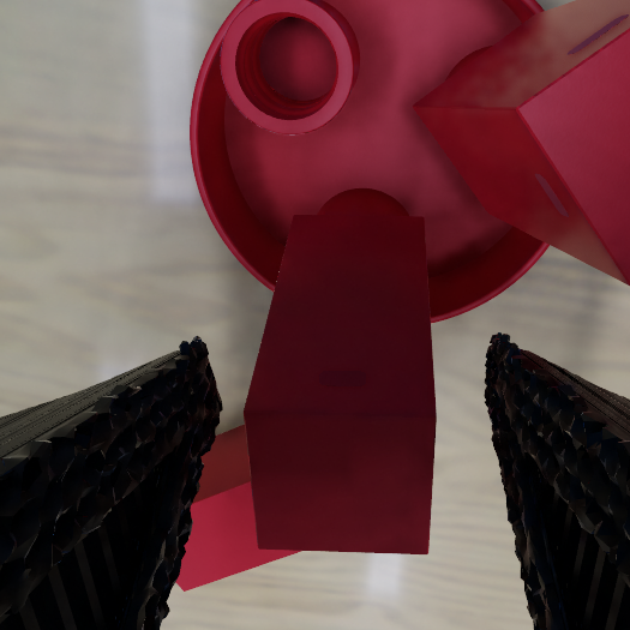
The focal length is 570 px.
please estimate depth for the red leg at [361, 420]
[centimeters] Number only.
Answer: 10.3
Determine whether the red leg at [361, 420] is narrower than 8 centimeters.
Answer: yes
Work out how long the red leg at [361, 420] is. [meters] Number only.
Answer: 0.077
